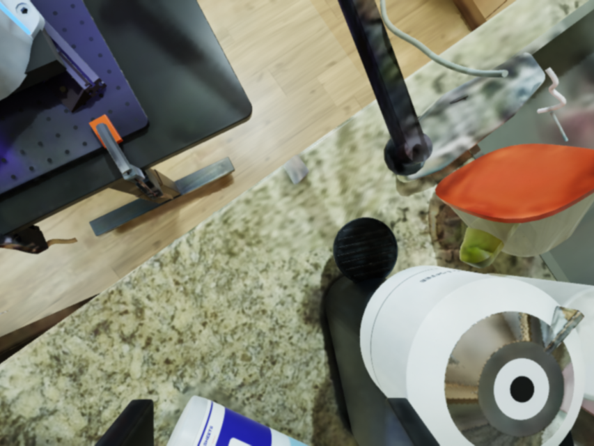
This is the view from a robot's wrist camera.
The Euclidean distance from the container at (473, 253) to the grey-brown square block at (294, 169) measures 28.2 centimetres.
The Euclidean distance from the spot at (218, 11) to the spot at (88, 86) measures 115.9 centimetres.
The grey-brown square block at (294, 169) appears at a camera distance of 51.0 centimetres.
Relative to the camera, the container at (473, 253) sits at a depth of 48.0 centimetres.
From where the picture was taken, the spot at (244, 242) is about 50.9 centimetres away.
The distance of the spot at (240, 379) from the spot at (529, 15) is about 78.7 centimetres.
